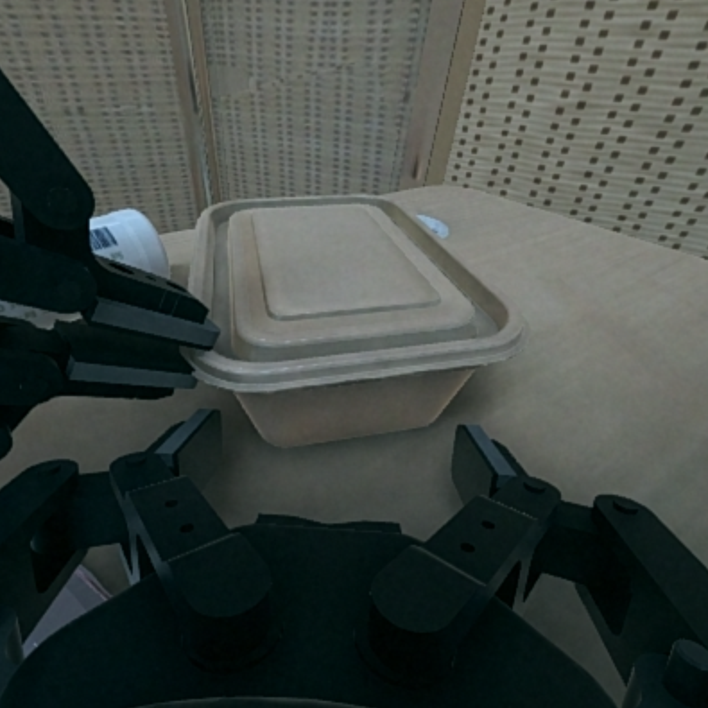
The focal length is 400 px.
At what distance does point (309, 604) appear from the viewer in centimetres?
6.4

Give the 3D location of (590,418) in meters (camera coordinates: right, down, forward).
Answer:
(0.111, 0.030, 0.194)

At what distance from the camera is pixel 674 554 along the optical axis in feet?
0.267

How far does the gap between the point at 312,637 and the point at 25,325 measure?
0.338 feet

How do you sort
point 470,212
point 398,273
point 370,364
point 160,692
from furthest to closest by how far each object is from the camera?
point 470,212, point 398,273, point 370,364, point 160,692

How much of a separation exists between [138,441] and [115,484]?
0.083 meters

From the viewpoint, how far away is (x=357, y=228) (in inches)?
8.24

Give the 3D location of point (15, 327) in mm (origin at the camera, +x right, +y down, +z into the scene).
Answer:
(-86, -7, 98)

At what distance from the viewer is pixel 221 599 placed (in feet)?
0.175

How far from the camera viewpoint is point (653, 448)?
18.1cm

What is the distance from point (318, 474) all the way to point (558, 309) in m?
0.208

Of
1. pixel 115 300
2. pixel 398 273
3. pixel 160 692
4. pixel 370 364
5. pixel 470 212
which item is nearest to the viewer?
pixel 160 692

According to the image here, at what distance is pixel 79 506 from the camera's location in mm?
92

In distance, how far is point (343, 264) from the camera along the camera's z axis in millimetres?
174

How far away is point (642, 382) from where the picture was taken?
0.219 meters

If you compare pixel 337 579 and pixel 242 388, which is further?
pixel 242 388

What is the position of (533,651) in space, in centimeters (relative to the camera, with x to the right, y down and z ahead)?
(2.6, 4.4, 5.9)

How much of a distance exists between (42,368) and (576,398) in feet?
0.710

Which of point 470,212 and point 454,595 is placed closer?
point 454,595

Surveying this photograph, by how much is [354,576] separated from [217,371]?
2.81 inches

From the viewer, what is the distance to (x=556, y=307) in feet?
0.919

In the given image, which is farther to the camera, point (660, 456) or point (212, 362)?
point (660, 456)
